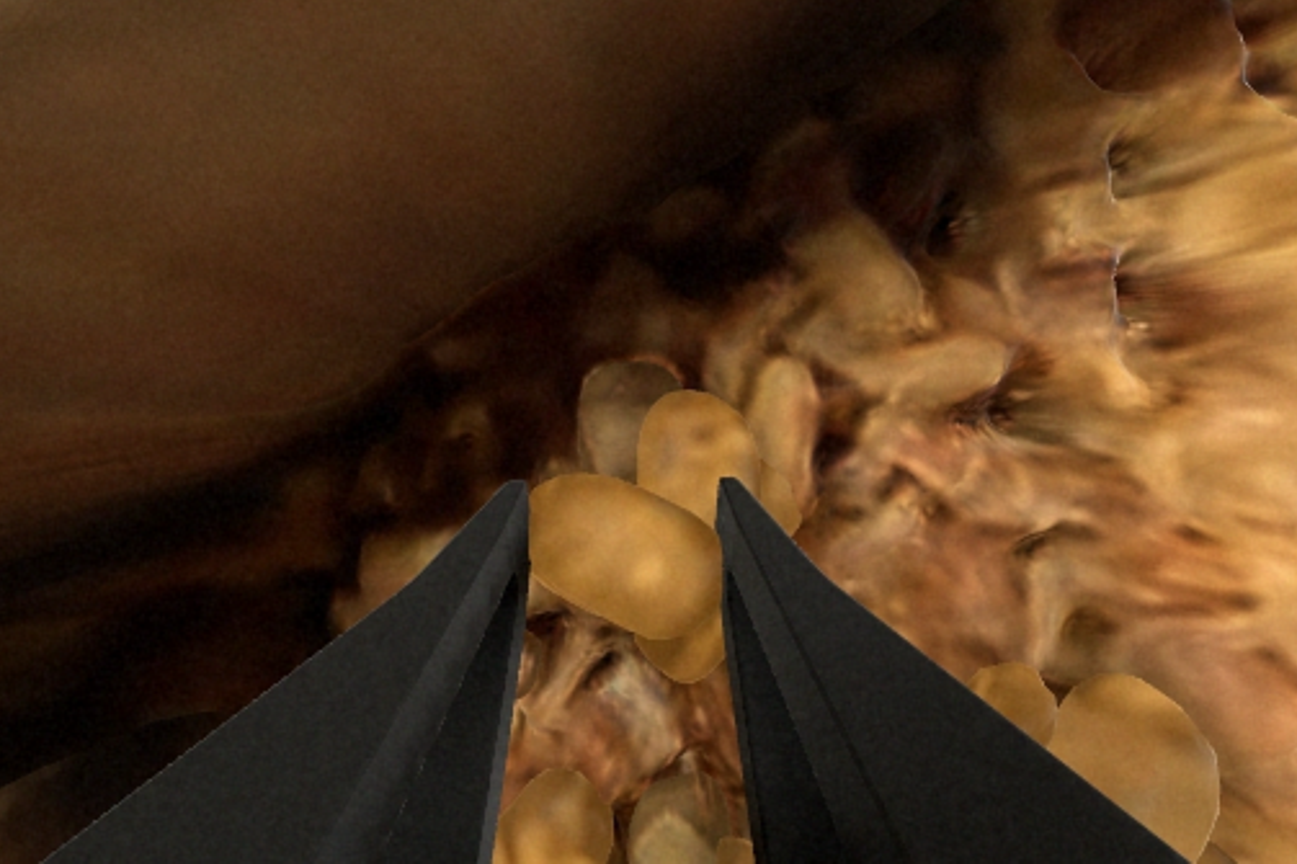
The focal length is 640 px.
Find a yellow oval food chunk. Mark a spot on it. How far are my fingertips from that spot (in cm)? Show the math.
Where the fingertips would meet: pixel (623, 506), depth ~ 11.1 cm
Yellow oval food chunk: pixel (627, 548), depth ~ 10.3 cm
Ahead = object depth - fingertip depth = 10.3 - 11.1 = -0.8 cm
Right of the fingertips ~ 0.1 cm
Down from the fingertips ~ 0.5 cm
Straight-line distance = sqrt(ahead**2 + right**2 + down**2) = sqrt((-0.8)**2 + 0.1**2 + 0.5**2) = 0.9 cm
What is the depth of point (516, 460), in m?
0.162
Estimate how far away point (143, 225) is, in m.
0.076
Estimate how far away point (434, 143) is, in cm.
9.2
